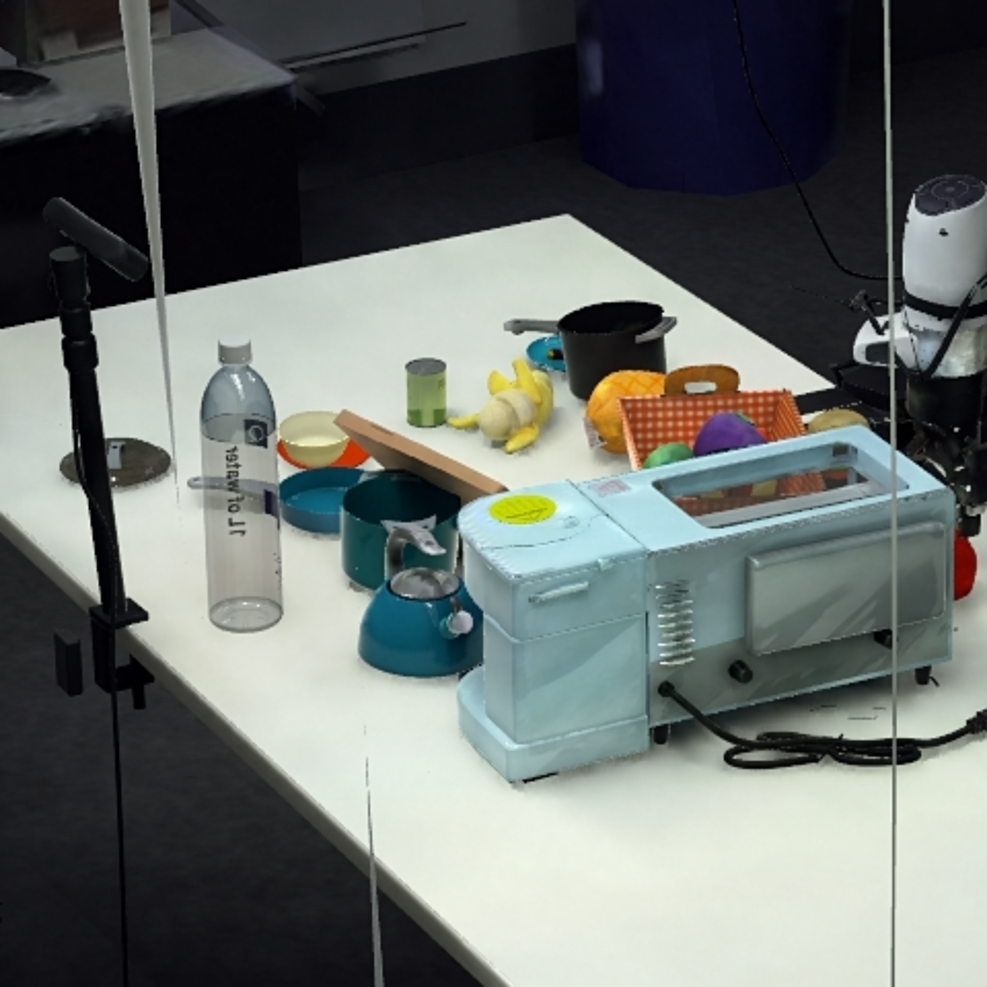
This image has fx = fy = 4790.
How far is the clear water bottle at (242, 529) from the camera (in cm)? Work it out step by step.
Real size ≈ 27.1 cm
Edge pixels: (236, 364), (246, 633)
Apparent size = √((246 − 236)² + (633 − 364)²) = 269 px
Distance = focal length × real size / apparent size = 4790 × 27.1 / 269 = 482.6 cm
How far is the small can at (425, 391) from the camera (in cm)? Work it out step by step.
Real size ≈ 7.4 cm
Edge pixels: (425, 358), (427, 427)
Apparent size = √((427 − 425)² + (427 − 358)²) = 69 px
Distance = focal length × real size / apparent size = 4790 × 7.4 / 69 = 513.7 cm
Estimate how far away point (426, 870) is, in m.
4.20
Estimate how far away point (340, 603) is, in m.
4.69
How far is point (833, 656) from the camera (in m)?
4.44
